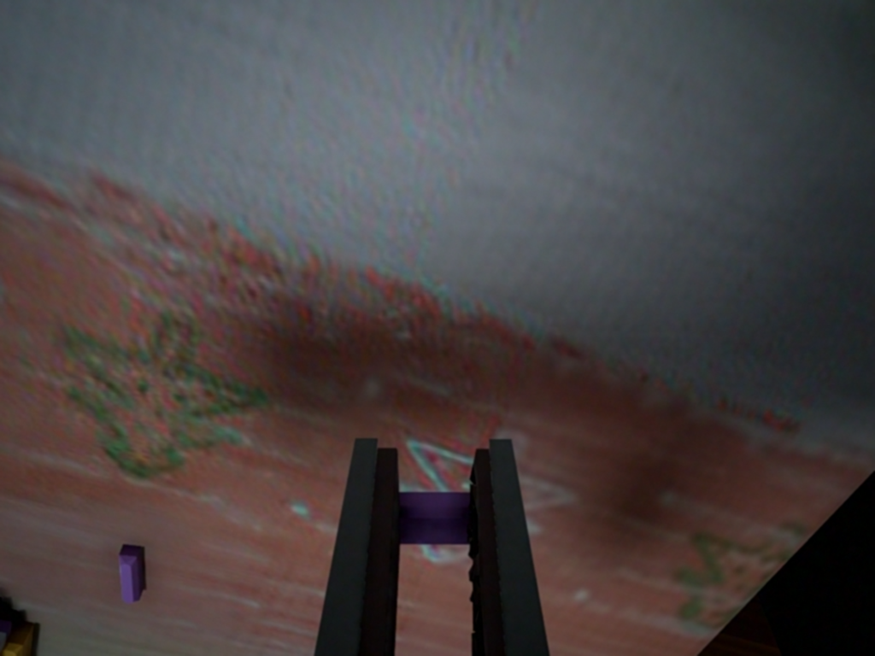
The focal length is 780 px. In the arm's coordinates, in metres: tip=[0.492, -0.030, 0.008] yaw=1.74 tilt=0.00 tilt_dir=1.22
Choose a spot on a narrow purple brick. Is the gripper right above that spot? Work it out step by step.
Narrow purple brick: pixel (133, 587)
Where the gripper would land: (433, 362)
Gap right in the picture ≈ -0.070 m
Gap up in the picture ≈ -0.062 m
Picture right, in the arm's axes = (cos(yaw), sin(yaw)) = (cos(1.74), sin(1.74)) = (-0.168, 0.986)
Picture up, in the arm's axes = (-sin(yaw), cos(yaw)) = (-0.986, -0.168)
Move = gap right × picture right + gap up × picture up = -0.070 × (-0.168, 0.986) + (-0.062) × (-0.986, -0.168) = (0.073, -0.059) m
New position = tip + move = (0.492, -0.030) + (0.073, -0.059) = (0.565, -0.089) m
Length of the move = √(0.073² + (-0.059)²) = 0.094 m
Lined up (within 0.02 m)? 0.094 ≥ 0.02, so no
